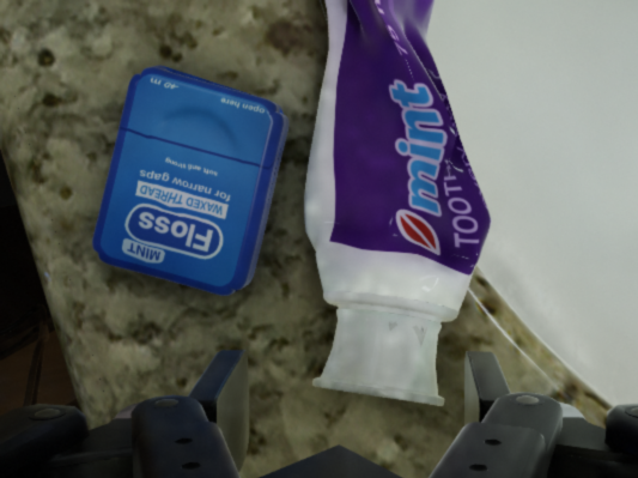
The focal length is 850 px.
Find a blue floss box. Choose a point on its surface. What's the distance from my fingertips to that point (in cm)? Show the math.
Where the fingertips would meet: at (357, 392), depth ≈ 19.4 cm
Blue floss box: at (182, 180), depth ≈ 20.7 cm
Ahead = object depth - fingertip depth = 20.7 - 19.4 = 1.3 cm
Right of the fingertips ≈ -4.3 cm
Down from the fingertips ≈ -4.9 cm
Total distance = √(ahead² + right² + down²) = √(1.3² + (-4.3)² + (-4.9)²) = 6.6 cm
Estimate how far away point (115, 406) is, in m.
0.232
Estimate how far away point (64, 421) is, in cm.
13.6
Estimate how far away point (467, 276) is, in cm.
20.0
